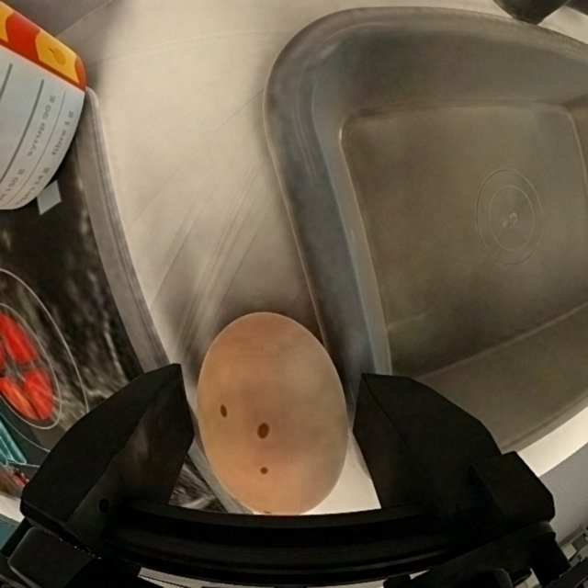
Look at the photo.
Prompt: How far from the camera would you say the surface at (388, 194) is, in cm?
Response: The depth is 13.7 centimetres.

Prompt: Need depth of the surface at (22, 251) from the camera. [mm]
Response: Roughly 75 millimetres.

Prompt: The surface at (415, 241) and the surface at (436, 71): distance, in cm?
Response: approx 8.4 centimetres

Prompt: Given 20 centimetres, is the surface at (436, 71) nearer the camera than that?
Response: yep

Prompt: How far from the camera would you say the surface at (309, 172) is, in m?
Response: The camera is 0.070 metres from the surface at (309, 172).

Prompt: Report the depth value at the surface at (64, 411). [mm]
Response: The depth is 89 millimetres.

